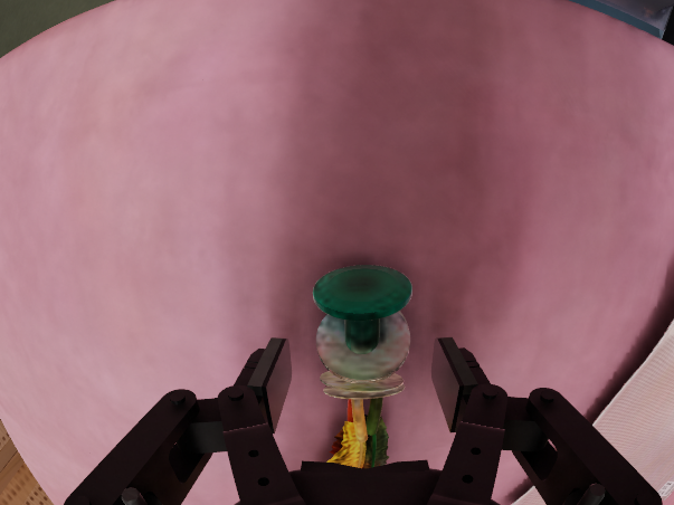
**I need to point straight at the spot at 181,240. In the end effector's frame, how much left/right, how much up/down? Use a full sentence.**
The in-plane displacement from the gripper axis to the spot at 181,240 amounts to 3.4 inches to the left and 1.9 inches up.

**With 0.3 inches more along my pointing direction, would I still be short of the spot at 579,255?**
yes

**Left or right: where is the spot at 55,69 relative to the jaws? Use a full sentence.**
Horizontally, the spot at 55,69 is offset from the gripper to the left.

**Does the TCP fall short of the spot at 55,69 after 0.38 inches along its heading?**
yes

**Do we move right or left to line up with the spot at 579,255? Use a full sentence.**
To line up with the spot at 579,255, the gripper must shift right.

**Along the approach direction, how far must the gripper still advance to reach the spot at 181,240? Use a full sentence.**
In the pointing direction, the distance still to close between the jaws and the spot at 181,240 is 0.8 inches.

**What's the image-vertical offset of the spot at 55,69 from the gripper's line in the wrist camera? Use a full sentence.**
From the hand camera's perspective, the spot at 55,69 is offset from the gripper centerline by 6.0 inches up.

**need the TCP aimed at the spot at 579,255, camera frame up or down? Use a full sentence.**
Per the wrist feed, pointing the jaws at the spot at 579,255 needs a move up.

